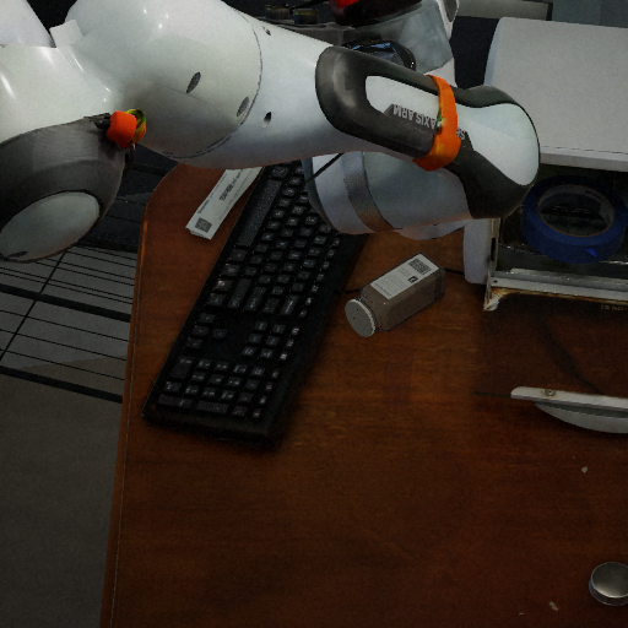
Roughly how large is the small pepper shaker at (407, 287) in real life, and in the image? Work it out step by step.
Actual size ≈ 11.1 cm
Edges: (351, 324), (441, 267)
Apparent size = √((441 - 351)² + (324 - 267)²) = 107 px
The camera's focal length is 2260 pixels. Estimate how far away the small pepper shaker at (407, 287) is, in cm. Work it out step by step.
Distance = focal length · actual size / apparent size = 2260 · 11.1 / 107 = 234.4 cm
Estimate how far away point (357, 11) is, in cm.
174.9
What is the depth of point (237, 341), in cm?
229.0
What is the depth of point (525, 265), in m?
2.36
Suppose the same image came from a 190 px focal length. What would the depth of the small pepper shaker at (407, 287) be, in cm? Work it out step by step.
Distance = focal length · actual size / apparent size = 190 · 11.1 / 107 = 19.7 cm
